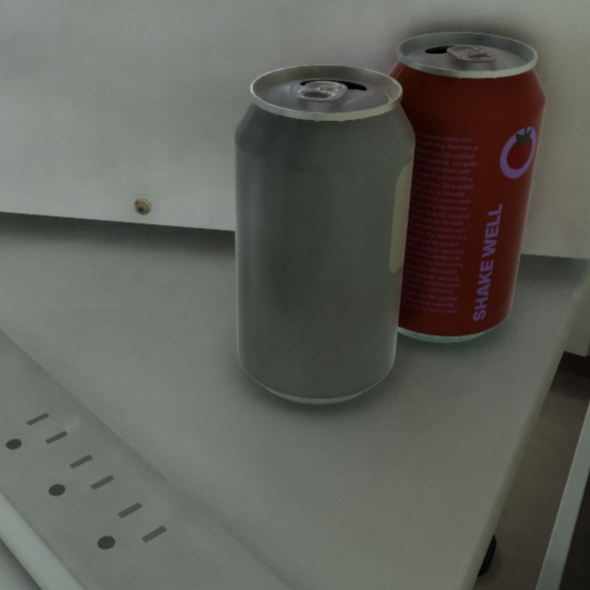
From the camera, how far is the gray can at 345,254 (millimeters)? ~320 mm
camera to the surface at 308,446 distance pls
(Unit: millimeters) ~342 mm
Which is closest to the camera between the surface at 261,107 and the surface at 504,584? the surface at 261,107
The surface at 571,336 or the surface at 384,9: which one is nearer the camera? the surface at 384,9
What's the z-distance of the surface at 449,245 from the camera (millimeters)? ~369 mm
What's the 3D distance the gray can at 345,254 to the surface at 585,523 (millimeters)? ~1154 mm
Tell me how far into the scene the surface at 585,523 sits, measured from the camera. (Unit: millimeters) ~1345 mm
